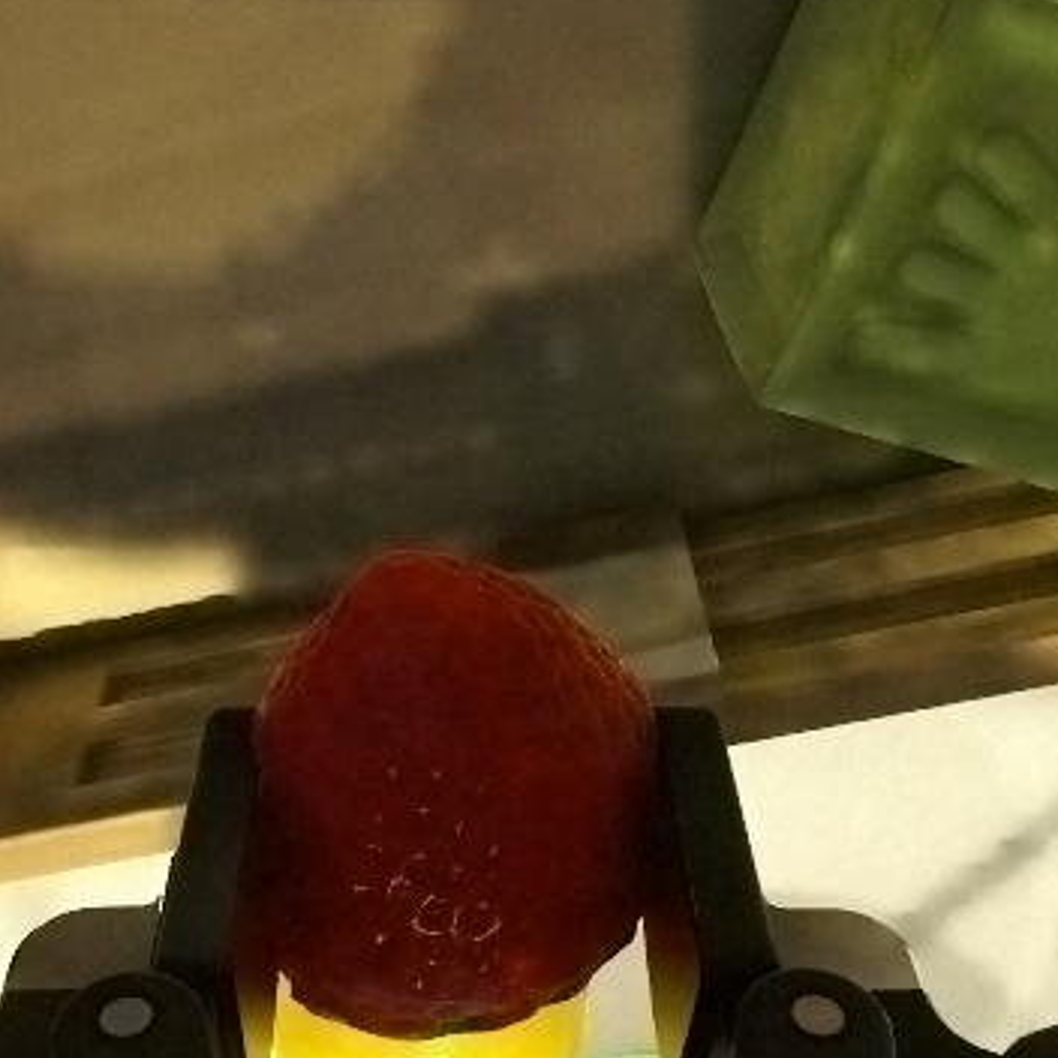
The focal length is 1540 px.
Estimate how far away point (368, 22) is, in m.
0.217
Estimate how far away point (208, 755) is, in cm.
14.9
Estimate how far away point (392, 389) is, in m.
0.246
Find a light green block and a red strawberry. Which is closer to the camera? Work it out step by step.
Light green block: pixel (1038, 172), depth ≈ 17.5 cm
Red strawberry: pixel (377, 752), depth ≈ 14.1 cm
Depths: 14.1 < 17.5
Closer: red strawberry
